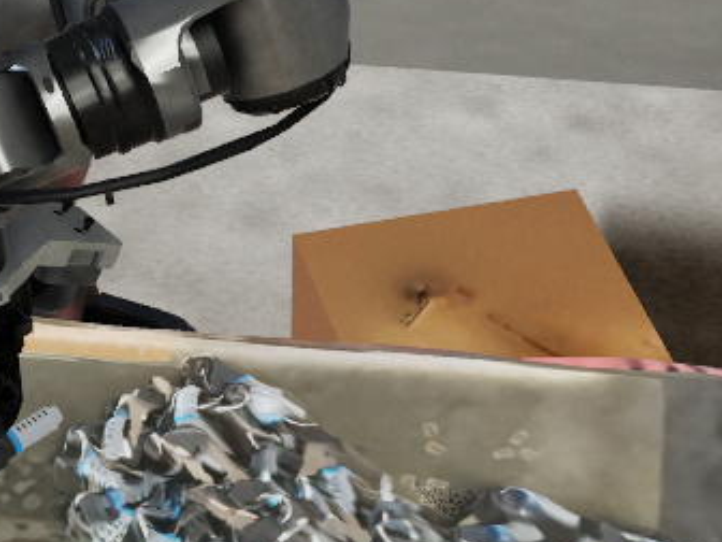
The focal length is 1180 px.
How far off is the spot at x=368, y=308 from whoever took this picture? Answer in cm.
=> 164 centimeters
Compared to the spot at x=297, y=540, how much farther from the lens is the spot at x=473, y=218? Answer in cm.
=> 116 centimeters
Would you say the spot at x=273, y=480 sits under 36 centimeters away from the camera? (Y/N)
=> N
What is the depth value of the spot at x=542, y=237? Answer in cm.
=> 177 centimeters
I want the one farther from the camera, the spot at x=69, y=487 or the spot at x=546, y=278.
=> the spot at x=546, y=278
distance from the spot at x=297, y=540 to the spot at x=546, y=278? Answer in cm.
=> 112 centimeters
